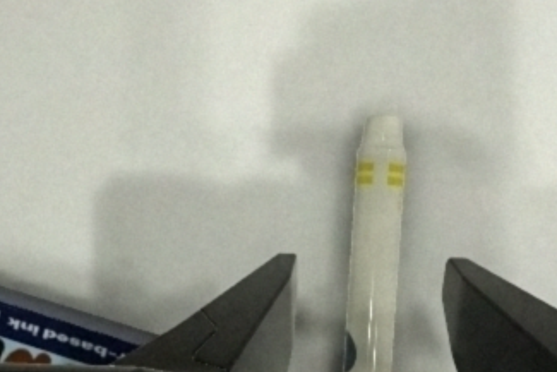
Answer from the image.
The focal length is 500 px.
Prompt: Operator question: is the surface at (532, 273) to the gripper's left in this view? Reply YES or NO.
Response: NO

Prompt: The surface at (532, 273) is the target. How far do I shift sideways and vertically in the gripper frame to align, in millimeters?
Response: right 53 millimeters, down 20 millimeters

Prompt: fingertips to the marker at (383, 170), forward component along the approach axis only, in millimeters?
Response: 38 millimeters

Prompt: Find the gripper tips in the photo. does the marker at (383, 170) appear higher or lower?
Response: higher

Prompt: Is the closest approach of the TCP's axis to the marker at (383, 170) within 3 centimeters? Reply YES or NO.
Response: YES

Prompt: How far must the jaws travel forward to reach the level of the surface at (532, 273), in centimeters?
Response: 3.8 centimeters

